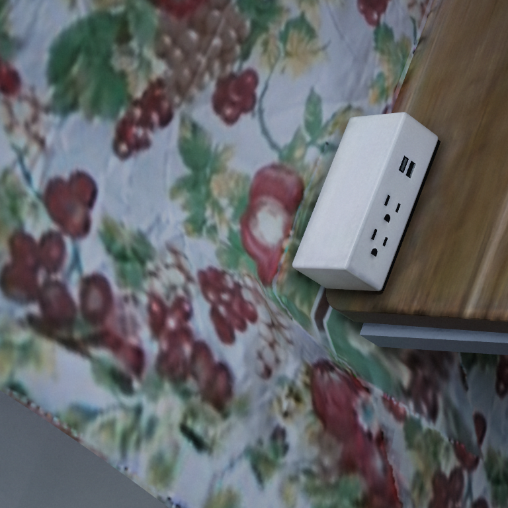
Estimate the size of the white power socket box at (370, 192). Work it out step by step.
Physical size ≈ 15.3 cm
Opposite edges: (333, 288), (403, 111)
Size in pixels = √((403 − 333)² + (288 − 111)²) = 190 px
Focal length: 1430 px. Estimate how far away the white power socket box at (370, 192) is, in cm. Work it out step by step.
Depth = focal length × physical size / size in pixels = 1430 × 15.3 / 190 = 115.2 cm
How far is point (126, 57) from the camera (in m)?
1.051
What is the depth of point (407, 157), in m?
1.145
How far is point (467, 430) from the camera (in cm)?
124.2
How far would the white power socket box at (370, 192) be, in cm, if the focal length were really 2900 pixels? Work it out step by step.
Depth = focal length × physical size / size in pixels = 2900 × 15.3 / 190 = 233.5 cm
